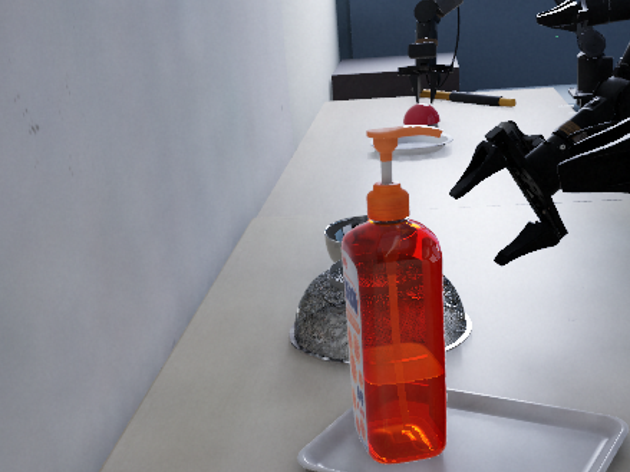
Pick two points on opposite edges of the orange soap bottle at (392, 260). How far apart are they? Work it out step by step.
Physical span ≈ 28.6 cm
Edge pixels: (391, 127), (396, 463)
Span in pixels = √((396 − 391)² + (463 − 127)²) = 336 px
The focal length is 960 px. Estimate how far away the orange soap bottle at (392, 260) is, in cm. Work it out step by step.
Distance = focal length × physical span / span in pixels = 960 × 28.6 / 336 = 81.7 cm
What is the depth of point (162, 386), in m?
1.054
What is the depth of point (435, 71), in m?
2.529
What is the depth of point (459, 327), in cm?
111.1
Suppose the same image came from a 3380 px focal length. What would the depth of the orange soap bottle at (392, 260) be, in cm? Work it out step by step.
Distance = focal length × physical span / span in pixels = 3380 × 28.6 / 336 = 287.7 cm
